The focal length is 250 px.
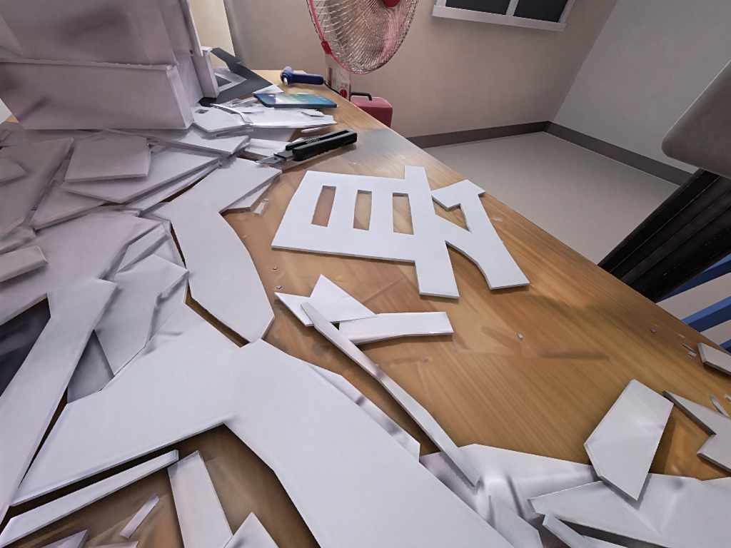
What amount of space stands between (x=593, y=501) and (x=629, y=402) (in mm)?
81

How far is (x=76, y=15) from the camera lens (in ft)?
0.843

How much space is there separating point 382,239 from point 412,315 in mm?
99

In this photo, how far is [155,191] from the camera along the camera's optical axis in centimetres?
28.4

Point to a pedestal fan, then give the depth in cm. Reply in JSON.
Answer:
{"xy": [351, 26], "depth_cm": 67.7}

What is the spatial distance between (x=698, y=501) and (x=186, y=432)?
0.901 ft

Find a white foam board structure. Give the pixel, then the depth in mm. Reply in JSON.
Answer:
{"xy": [66, 81], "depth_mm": 286}

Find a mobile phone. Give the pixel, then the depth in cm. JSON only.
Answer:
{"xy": [287, 100], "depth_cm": 53.6}

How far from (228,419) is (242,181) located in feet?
0.911

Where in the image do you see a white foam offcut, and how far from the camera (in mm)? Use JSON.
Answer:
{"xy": [243, 310], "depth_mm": 198}

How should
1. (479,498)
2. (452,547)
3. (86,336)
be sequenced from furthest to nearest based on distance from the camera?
(86,336)
(479,498)
(452,547)

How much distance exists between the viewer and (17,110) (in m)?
0.289

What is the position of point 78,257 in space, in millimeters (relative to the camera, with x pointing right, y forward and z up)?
(-238, 212, 13)

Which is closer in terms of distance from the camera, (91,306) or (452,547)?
(452,547)

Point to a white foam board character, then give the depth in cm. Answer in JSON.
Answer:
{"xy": [425, 242], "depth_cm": 27.6}

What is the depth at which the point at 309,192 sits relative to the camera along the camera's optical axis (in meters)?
0.327

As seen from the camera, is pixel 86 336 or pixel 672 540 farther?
pixel 86 336

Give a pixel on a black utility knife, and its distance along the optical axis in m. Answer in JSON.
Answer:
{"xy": [302, 150], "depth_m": 0.372}

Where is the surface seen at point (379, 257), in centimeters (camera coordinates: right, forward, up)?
(1.4, 25.5, 1.6)

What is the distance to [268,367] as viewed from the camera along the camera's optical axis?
0.541 ft

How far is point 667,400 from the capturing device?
6.94 inches

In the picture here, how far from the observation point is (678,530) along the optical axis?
0.125 m

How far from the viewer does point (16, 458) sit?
0.121 meters
